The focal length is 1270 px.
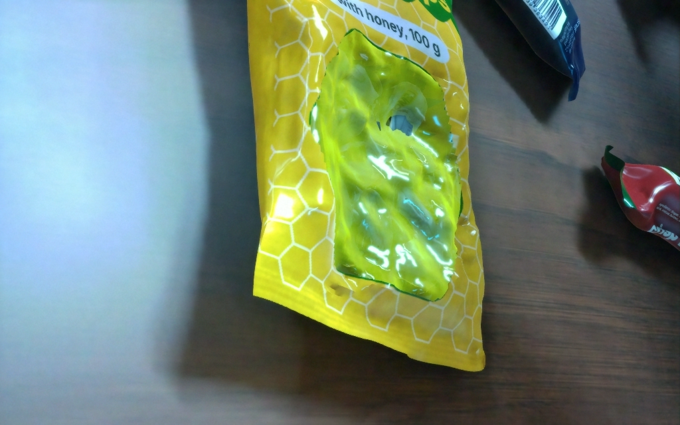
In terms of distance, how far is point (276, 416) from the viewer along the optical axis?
0.372 meters

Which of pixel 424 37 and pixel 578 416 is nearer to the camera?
pixel 424 37

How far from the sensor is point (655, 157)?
21.65 inches

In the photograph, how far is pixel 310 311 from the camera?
36.0 centimetres

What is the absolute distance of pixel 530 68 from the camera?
510 mm

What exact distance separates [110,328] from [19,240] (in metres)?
0.034

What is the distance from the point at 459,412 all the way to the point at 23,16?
189mm

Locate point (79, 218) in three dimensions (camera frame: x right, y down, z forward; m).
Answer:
(-0.072, 0.002, 0.349)

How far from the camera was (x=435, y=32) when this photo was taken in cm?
43.4

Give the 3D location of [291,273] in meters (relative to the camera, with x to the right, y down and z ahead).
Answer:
(-0.013, 0.017, 0.354)

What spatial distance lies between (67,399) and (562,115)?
0.261m

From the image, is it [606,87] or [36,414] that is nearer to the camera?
[36,414]

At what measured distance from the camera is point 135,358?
34.7 cm

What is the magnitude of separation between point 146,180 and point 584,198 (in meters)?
0.207

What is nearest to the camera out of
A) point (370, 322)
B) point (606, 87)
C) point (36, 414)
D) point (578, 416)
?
point (36, 414)

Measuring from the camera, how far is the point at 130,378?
34.4cm

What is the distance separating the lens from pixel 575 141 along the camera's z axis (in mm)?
514

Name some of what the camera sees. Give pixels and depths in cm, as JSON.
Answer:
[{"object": "dark blue candy bar", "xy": [560, 26], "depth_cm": 49.3}, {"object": "yellow candy bag", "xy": [371, 76], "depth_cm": 40.2}]
